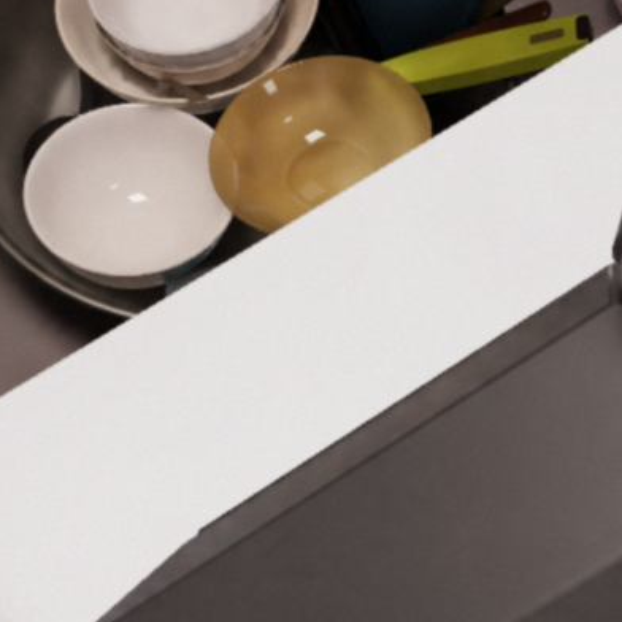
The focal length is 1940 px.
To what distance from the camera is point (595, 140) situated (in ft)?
2.850

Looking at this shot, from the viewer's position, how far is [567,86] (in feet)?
2.901

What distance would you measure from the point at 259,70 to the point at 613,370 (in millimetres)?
732

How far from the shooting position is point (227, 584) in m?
0.427

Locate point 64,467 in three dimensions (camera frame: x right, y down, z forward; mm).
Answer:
(-102, 64, 810)

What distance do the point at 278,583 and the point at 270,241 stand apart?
1.457 feet

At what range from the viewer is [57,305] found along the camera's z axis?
3.493 ft

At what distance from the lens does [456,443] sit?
1.344 feet

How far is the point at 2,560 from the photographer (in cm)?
79.2

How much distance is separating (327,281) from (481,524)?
448 millimetres

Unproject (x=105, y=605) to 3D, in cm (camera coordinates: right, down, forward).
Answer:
(-8.1, 11.7, 77.9)

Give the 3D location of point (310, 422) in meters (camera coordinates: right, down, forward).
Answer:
(0.000, 0.046, 0.811)

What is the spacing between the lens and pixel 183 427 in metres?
0.815

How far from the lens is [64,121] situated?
1101 mm

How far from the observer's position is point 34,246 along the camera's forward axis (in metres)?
1.044
